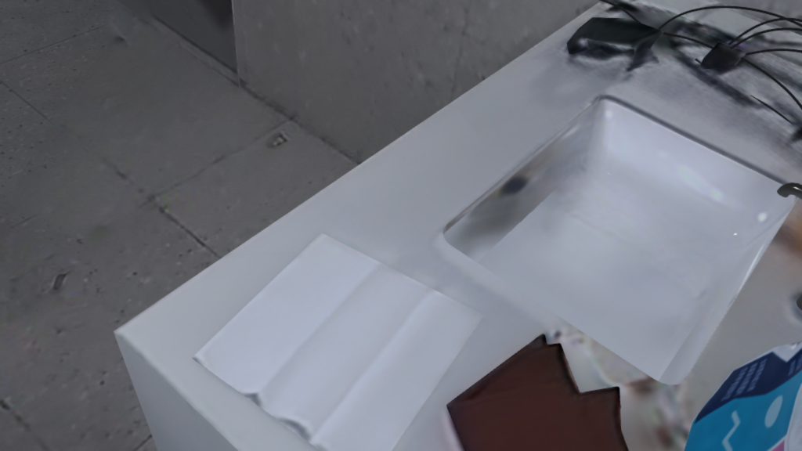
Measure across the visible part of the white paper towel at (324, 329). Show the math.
Real size ~ 21.3 cm
Edges: (264, 288), (426, 399)
Size in the image = sqrt((426 - 264)**2 + (399 - 288)**2) = 196 px
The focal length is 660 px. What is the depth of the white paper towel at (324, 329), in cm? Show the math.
Distance from the camera = focal length * real size / size in the image = 660 * 21.3 / 196 = 71.7 cm
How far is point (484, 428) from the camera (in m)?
0.62
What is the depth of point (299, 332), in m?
0.68
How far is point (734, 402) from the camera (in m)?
0.62
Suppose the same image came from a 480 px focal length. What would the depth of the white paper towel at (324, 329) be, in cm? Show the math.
Distance from the camera = focal length * real size / size in the image = 480 * 21.3 / 196 = 52.2 cm
